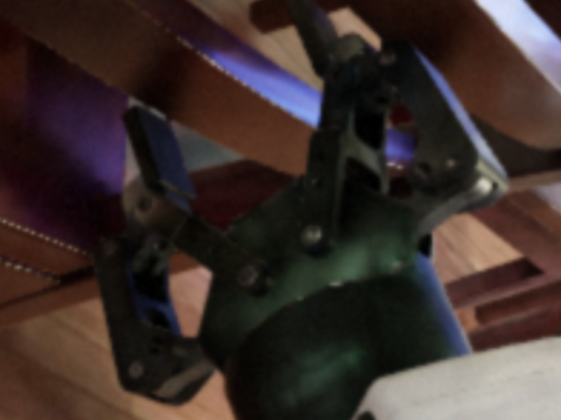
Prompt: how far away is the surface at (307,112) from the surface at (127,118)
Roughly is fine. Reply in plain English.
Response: The vector from the surface at (127,118) to the surface at (307,112) has a length of 7 cm.

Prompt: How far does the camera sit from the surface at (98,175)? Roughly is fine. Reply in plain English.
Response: The depth at the surface at (98,175) is 68 cm.

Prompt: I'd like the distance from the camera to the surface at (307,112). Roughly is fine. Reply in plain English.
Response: The distance from the camera to the surface at (307,112) is 49 cm.

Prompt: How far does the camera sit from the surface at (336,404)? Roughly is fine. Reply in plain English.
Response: Along the camera's viewing axis, the surface at (336,404) is 35 cm out.

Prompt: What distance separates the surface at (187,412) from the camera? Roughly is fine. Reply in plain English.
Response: In camera coordinates, the surface at (187,412) has a depth of 146 cm.

